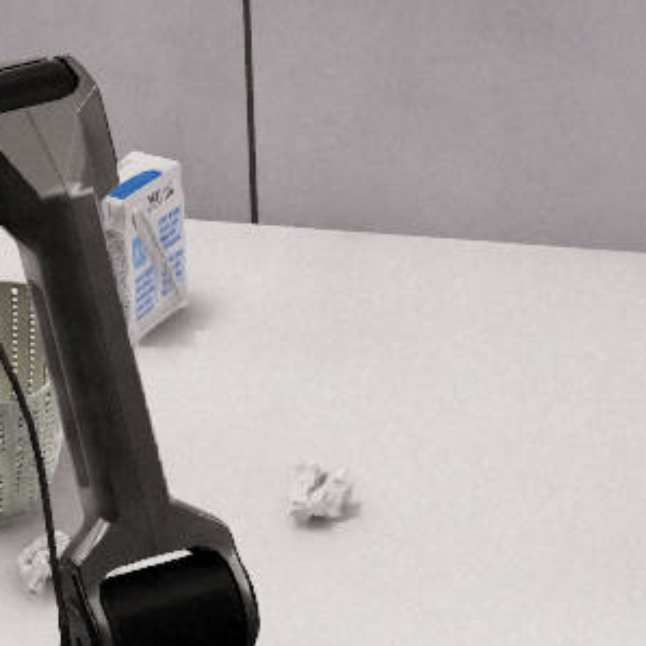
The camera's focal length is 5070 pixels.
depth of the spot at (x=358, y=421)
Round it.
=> 11 feet.
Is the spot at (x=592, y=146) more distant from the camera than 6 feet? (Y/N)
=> Y.
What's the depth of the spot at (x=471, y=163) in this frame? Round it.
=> It's 11 feet away.
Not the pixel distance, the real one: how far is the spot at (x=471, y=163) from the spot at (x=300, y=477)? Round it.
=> 1 foot or so.
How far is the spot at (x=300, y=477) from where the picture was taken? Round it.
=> Somewhere near 10 feet.
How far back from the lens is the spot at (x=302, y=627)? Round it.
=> Roughly 10 feet from the viewpoint.
